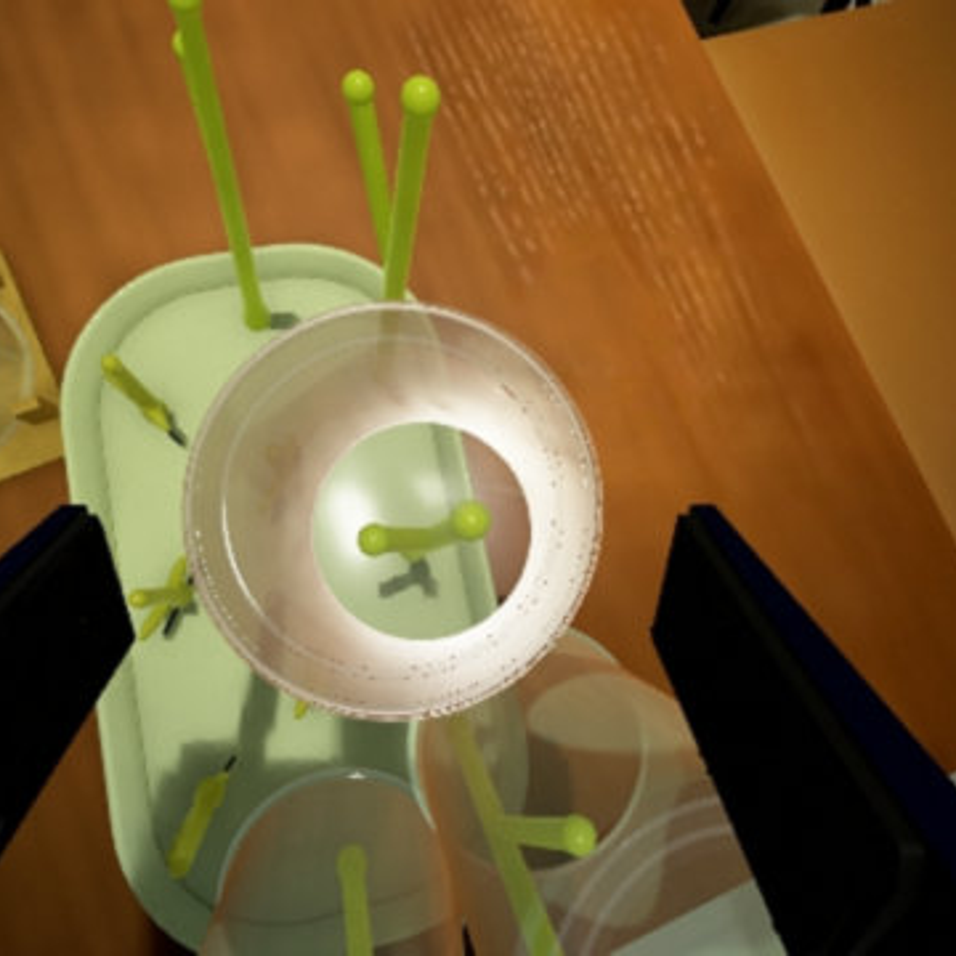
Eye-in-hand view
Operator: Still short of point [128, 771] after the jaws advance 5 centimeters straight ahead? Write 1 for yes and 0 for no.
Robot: 1
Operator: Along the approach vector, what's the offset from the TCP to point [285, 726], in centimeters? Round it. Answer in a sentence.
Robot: The forward offset of point [285, 726] from the gripper's fingertips along the tool axis is 10 centimeters.
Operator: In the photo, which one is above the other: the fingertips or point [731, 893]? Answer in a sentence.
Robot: The fingertips appear above point [731, 893] in the photo.
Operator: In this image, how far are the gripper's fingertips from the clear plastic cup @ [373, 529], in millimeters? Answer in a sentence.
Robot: From the fingertips, the distance to the clear plastic cup @ [373, 529] comes to 9 millimeters.
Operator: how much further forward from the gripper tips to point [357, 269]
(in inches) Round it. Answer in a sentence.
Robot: Moving straight along its axis, the tool tip reaches the level of point [357, 269] after 9 inches.
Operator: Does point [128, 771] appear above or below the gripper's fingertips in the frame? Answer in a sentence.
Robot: Point [128, 771] appears below the gripper's fingertips in the frame.
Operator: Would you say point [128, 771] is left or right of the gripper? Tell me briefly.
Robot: Relative to my fingers, point [128, 771] is on my left.
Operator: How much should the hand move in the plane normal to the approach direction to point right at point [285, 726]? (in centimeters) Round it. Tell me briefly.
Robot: Move 6 centimeters left and 15 centimeters down.
